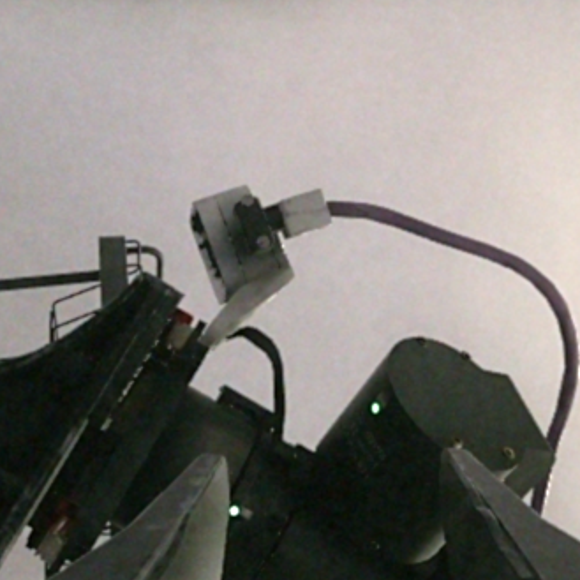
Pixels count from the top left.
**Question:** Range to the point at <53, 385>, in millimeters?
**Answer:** 272 mm.

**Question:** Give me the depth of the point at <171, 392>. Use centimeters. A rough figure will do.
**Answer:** 28 cm.

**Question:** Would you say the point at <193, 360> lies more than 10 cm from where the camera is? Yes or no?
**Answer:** Yes.

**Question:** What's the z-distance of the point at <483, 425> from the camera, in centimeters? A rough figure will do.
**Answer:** 26 cm.

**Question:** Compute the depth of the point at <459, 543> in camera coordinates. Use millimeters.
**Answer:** 126 mm.

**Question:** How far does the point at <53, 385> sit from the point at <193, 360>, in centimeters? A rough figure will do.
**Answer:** 5 cm.

